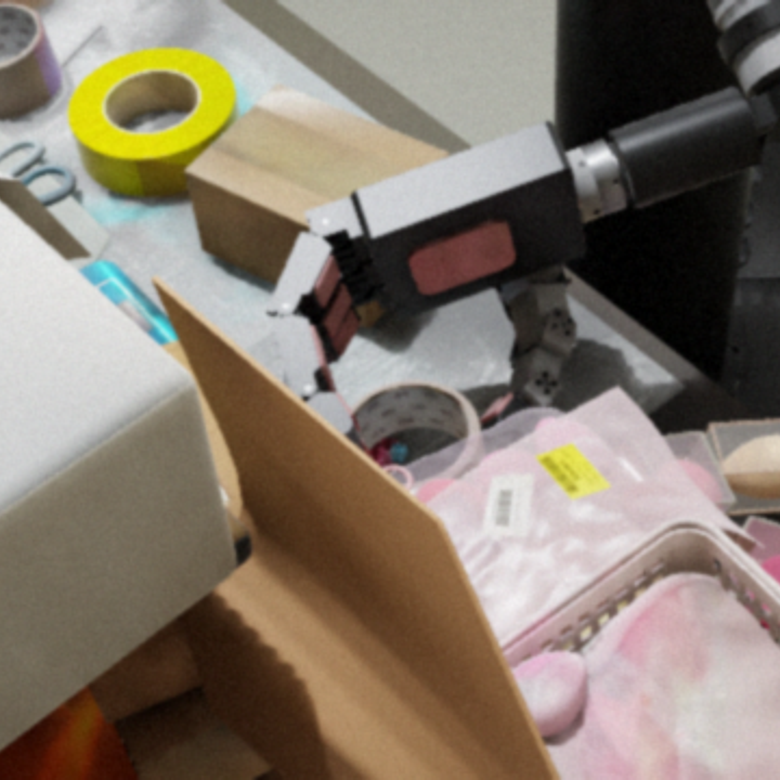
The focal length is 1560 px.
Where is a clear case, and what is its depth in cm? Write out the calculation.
Position in the image: (761, 484)
Edges: (764, 420), (771, 510)
Span in pixels = sqrt((771 - 764)^2 + (510 - 420)^2) = 90 px
Actual span: about 5.9 cm
Depth = focal length * actual span / span in pixels = 1560 * 5.9 / 90 = 102.3 cm
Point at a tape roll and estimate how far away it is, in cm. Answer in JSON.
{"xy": [22, 29], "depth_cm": 134.8}
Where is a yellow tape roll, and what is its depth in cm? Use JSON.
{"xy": [105, 107], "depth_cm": 125.1}
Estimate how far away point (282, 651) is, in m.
0.703
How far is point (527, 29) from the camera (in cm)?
251.9
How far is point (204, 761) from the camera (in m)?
0.798
